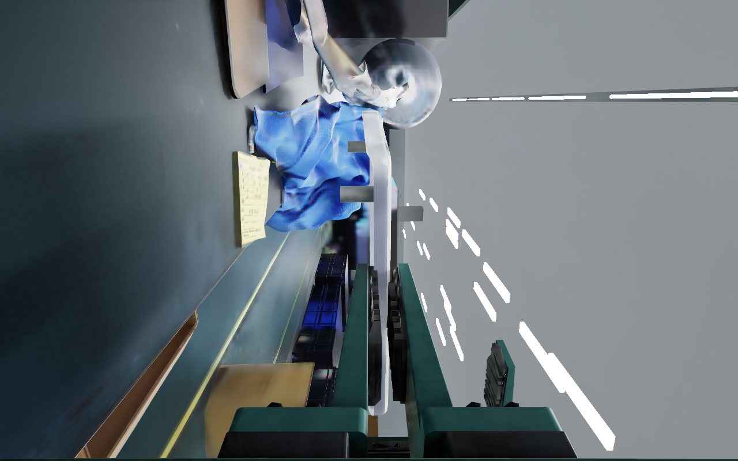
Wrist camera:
- what is distance of the spot at <137, 333> to the camera
- 271 mm
- Does the spot at <177, 235> or the yellow note at <248, 186> sit farther from the camera?
- the yellow note at <248, 186>
- What depth does the camera see the spot at <143, 112> at?
- 281 mm
- Which one is more distant from the lens: the spot at <398, 280> or the spot at <328, 457>?
- the spot at <398, 280>
- Depth estimate for the spot at <104, 397>, please.
- 237 mm
- What is the depth value of the spot at <225, 140>?
- 446 mm
